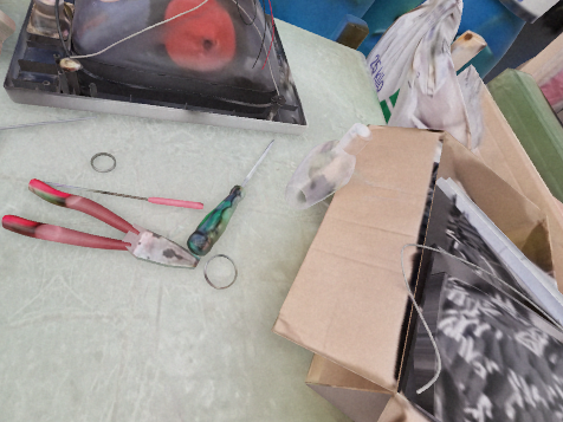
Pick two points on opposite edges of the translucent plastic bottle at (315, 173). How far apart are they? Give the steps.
True size ≈ 6.1 cm
Endpoints: (302, 160), (334, 192)
Size in pixels = √((334 - 302)² + (192 - 160)²) = 45 px
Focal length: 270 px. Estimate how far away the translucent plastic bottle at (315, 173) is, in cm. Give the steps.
Depth = focal length × true size / size in pixels = 270 × 6.1 / 45 = 36.6 cm
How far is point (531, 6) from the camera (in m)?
0.732
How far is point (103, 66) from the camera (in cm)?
35.2
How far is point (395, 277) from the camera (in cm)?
27.2
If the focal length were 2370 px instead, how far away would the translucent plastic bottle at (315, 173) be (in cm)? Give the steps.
Depth = focal length × true size / size in pixels = 2370 × 6.1 / 45 = 321.3 cm
